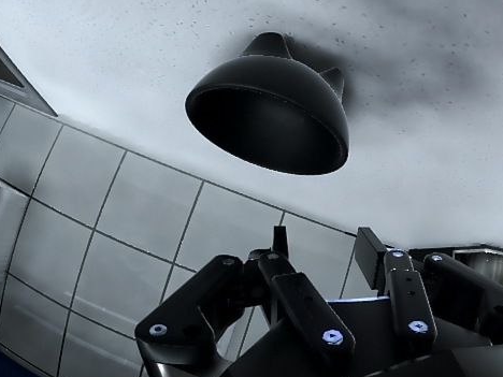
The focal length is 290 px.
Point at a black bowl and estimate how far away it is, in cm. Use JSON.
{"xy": [259, 115], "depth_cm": 25.5}
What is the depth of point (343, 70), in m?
0.201
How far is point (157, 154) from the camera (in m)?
0.579
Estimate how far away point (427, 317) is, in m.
0.075
